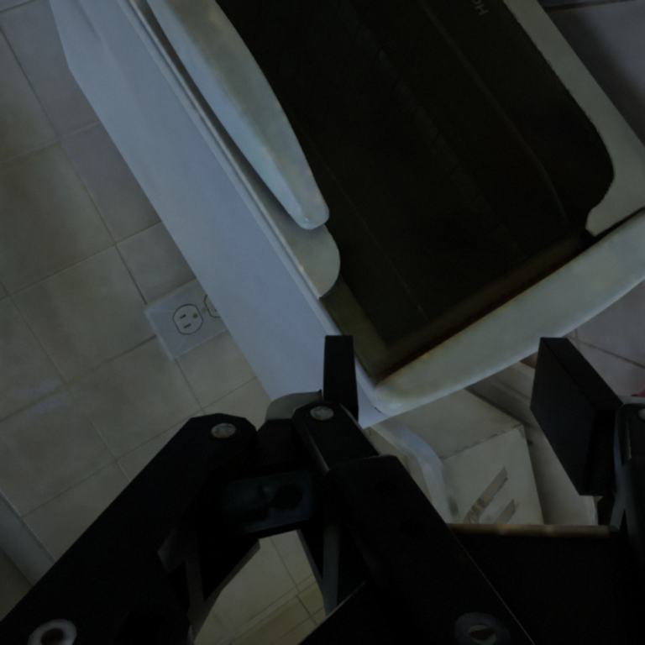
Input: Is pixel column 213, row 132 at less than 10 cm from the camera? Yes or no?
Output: No.
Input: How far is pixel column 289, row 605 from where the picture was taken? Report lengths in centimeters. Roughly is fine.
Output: 92 cm.
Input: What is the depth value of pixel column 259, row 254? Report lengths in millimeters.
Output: 300 mm.
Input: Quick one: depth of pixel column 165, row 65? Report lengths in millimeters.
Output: 279 mm.
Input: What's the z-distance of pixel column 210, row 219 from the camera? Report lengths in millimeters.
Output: 348 mm.
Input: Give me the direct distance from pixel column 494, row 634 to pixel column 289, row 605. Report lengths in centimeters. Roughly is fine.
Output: 93 cm.
